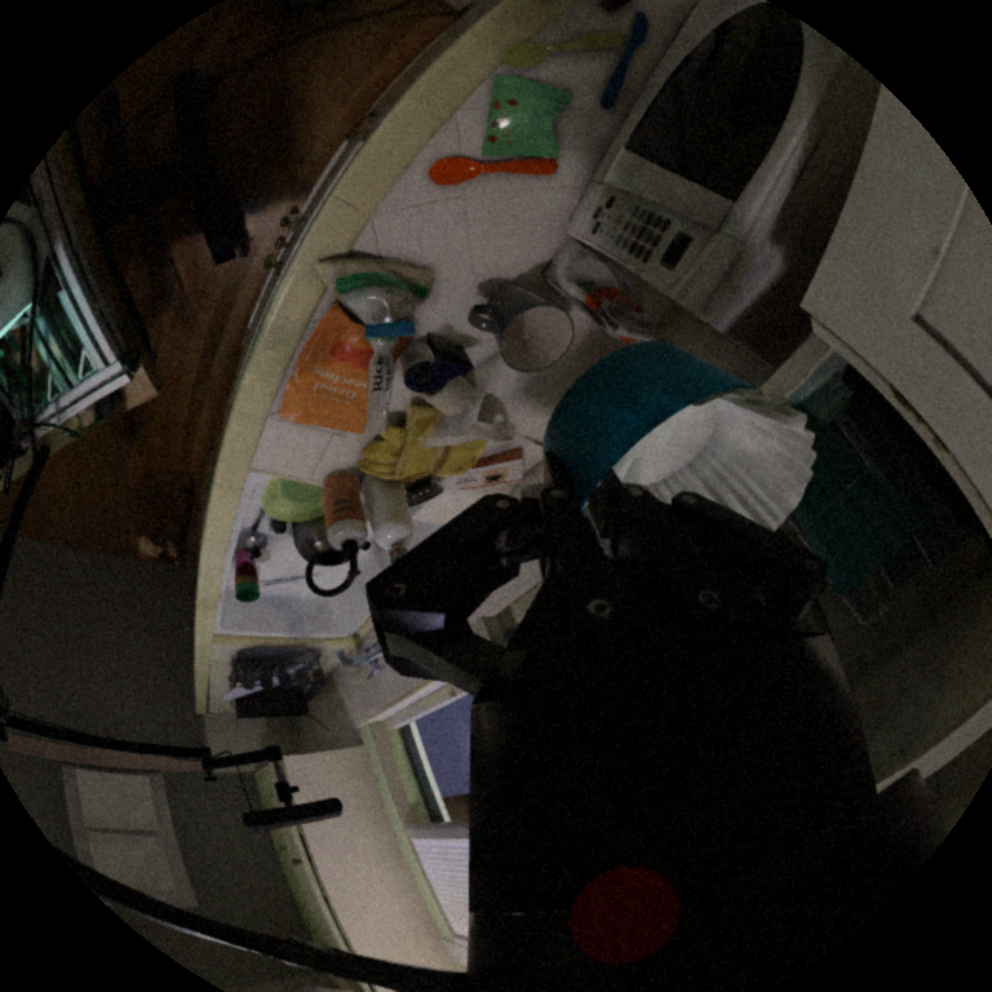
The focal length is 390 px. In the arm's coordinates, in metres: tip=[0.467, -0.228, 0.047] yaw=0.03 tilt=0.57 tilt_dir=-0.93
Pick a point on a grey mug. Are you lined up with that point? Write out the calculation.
Grey mug: pixel (528, 344)
Where the gripper would land: (552, 446)
Gap right in the image ~ 0.134 m (measured in the arm's xy plane; from this camera angle, the point appears left of the landing spot)
Gap up in the image ~ -0.150 m (measured in the arm's xy plane; from this camera angle, the point appears above the landing spot)
Image right, in the arm's axes = (cos(yaw), sin(yaw)) = (cos(0.03), sin(0.03)) = (1.000, 0.030)
Image up, in the arm's axes = (-sin(yaw), cos(yaw)) = (-0.030, 1.000)
Move = gap right * image right + gap up * image up = 0.134 * (1.000, 0.030) + (-0.150) * (-0.030, 1.000) = (0.139, -0.146) m
New position = tip + move = (0.467, -0.228) + (0.139, -0.146) = (0.606, -0.374) m
Length of the move = sqrt(0.139**2 + (-0.146)**2) = 0.202 m
Lined up (within 0.02 m)? 0.202 >= 0.02, so no
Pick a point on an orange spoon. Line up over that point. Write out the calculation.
Orange spoon: pixel (457, 168)
Where the gripper would land: (552, 446)
Gap right in the image ~ 0.063 m (measured in the arm's xy plane; from this camera angle, the point appears left of the landing spot)
Gap up in the image ~ 0.085 m
Image right, in the arm's axes = (cos(yaw), sin(yaw)) = (cos(0.03), sin(0.03)) = (1.000, 0.030)
Image up, in the arm's axes = (-sin(yaw), cos(yaw)) = (-0.030, 1.000)
Move = gap right * image right + gap up * image up = 0.063 * (1.000, 0.030) + 0.085 * (-0.030, 1.000) = (0.060, 0.087) m
New position = tip + move = (0.467, -0.228) + (0.060, 0.087) = (0.527, -0.141) m
Length of the move = sqrt(0.060**2 + 0.087**2) = 0.106 m
Lined up to begin with (within 0.02 m)? 0.106 >= 0.02, so no
